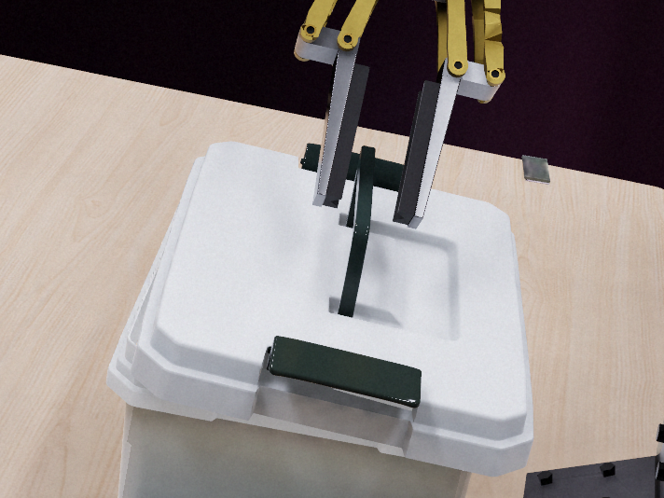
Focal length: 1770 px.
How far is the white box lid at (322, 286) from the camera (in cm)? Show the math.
Real span ≈ 17.6 cm
Opposite edges: (164, 249), (525, 334)
Apparent span = √((525 − 164)² + (334 − 249)²) = 371 px
Depth = focal length × real span ÷ apparent span = 1770 × 17.6 ÷ 371 = 84.0 cm
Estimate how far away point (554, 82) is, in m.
2.35
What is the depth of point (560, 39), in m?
2.33
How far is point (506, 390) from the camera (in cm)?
78.8
